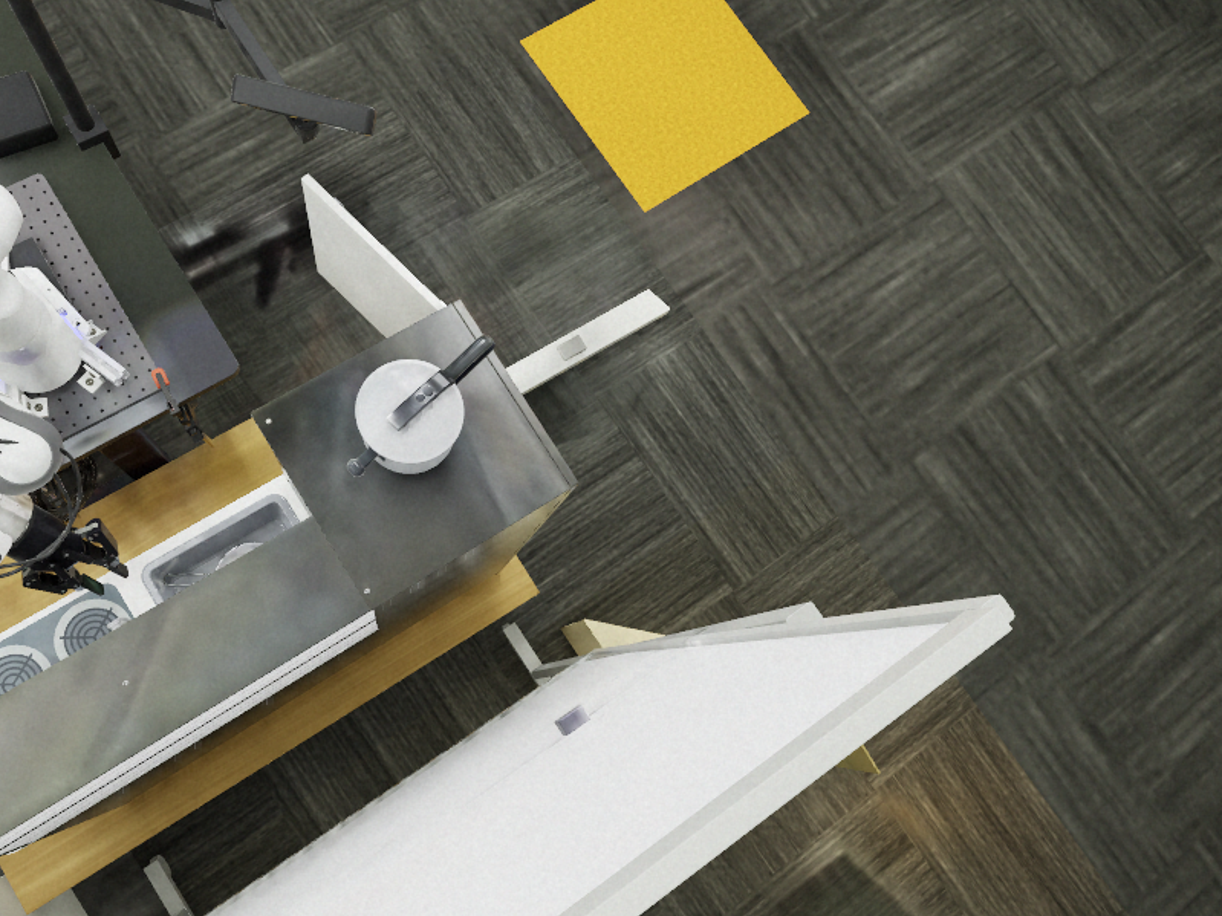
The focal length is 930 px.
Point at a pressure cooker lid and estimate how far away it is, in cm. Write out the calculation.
Position in the image: (389, 399)
Opposite edges: (418, 361), (444, 451)
Size in the image = sqrt((444 - 418)^2 + (451 - 361)^2) = 94 px
Physical size: about 11.5 cm
Depth = focal length * physical size / size in the image = 930 * 11.5 / 94 = 113.8 cm
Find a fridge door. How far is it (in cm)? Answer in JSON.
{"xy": [343, 240], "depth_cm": 131.0}
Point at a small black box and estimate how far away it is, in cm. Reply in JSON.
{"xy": [17, 123], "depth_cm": 163.4}
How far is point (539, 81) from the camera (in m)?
2.619
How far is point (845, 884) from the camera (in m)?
2.301
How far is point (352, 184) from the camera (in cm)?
249.1
